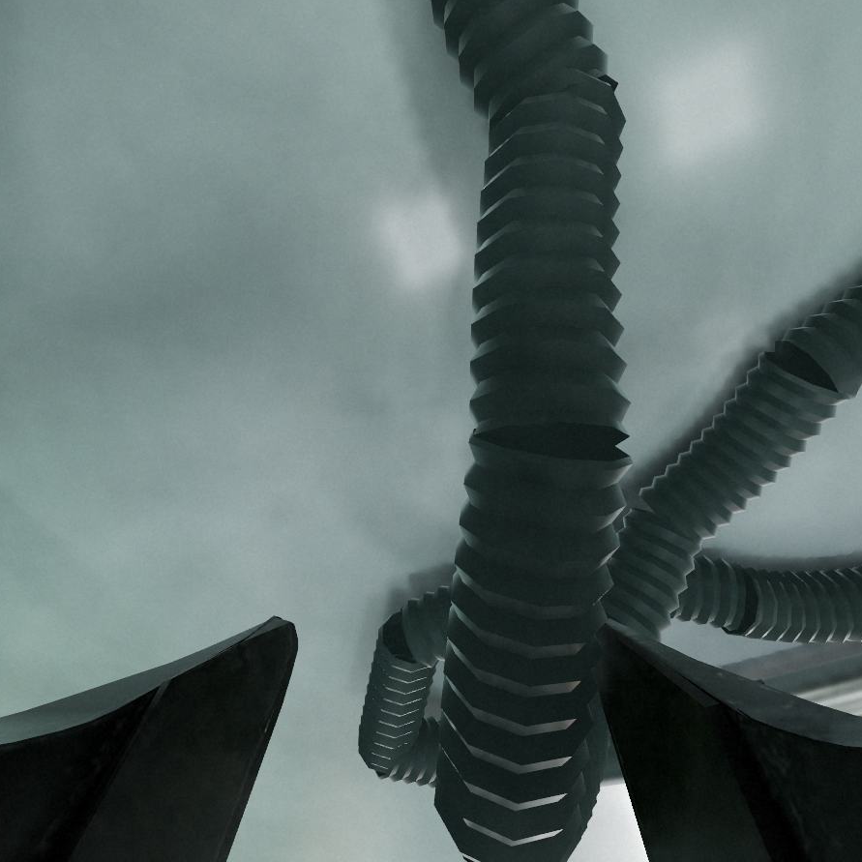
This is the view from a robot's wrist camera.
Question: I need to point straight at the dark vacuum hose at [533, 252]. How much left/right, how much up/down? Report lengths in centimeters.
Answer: right 2.1 cm, up 8.7 cm

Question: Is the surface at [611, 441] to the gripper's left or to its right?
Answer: right

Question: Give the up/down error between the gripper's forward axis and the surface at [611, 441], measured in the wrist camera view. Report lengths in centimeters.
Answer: up 4.5 cm

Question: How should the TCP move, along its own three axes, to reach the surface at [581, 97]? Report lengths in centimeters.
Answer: right 3.5 cm, up 11.8 cm, forward 5.4 cm

